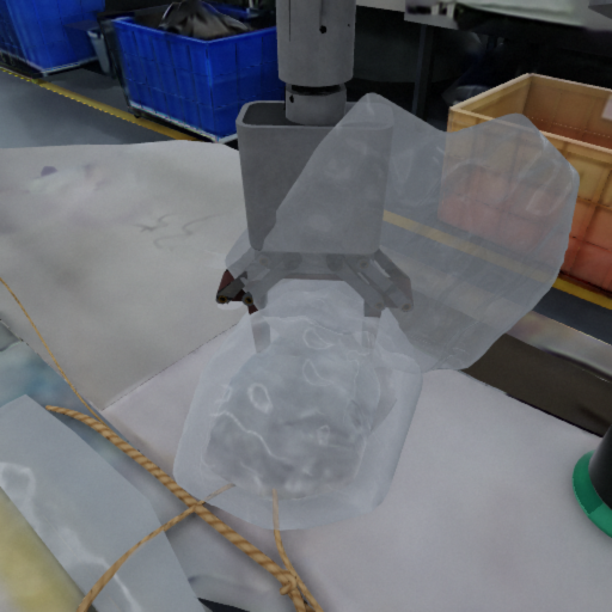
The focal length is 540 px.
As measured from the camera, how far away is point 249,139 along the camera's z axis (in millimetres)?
294

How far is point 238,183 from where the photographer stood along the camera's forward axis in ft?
2.10

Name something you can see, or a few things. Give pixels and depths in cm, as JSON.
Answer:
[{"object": "tan cord", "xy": [194, 506], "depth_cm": 32.1}]

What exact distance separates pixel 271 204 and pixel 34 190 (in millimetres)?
477

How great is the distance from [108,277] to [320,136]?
0.31 m

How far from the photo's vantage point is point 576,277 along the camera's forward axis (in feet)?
5.87

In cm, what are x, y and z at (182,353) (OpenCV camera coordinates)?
(-10.0, 3.8, 43.5)

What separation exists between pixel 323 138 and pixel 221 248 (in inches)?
11.29

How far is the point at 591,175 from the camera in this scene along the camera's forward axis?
1.57 m

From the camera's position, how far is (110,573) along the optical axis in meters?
0.28

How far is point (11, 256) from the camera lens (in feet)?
1.80

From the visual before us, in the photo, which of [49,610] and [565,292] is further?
[565,292]

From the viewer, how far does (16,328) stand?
461 mm

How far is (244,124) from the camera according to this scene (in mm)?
292

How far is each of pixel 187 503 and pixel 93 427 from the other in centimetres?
9.4

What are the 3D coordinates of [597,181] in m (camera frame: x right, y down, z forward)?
(0.849, -0.364, 1.572)

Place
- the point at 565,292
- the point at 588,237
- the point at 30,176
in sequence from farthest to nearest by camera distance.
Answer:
the point at 565,292, the point at 588,237, the point at 30,176

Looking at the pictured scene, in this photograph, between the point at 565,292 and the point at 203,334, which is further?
the point at 565,292
